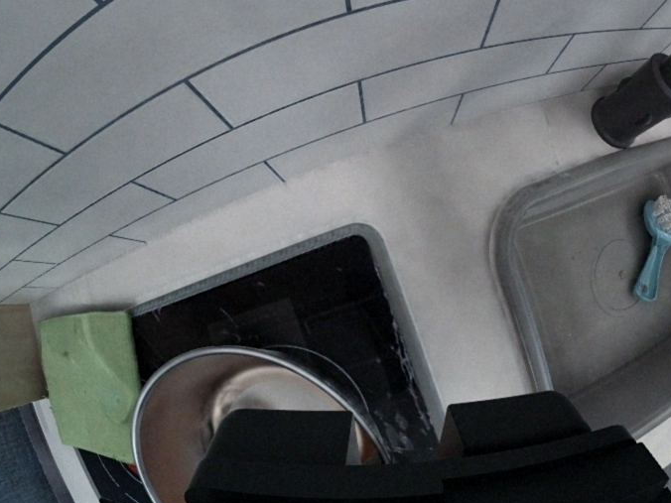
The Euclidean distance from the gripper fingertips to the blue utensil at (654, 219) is 272 millimetres.
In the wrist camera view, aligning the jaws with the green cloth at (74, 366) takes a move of 211 millimetres to the left and 0 millimetres up.
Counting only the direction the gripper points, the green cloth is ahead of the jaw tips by 44 millimetres.
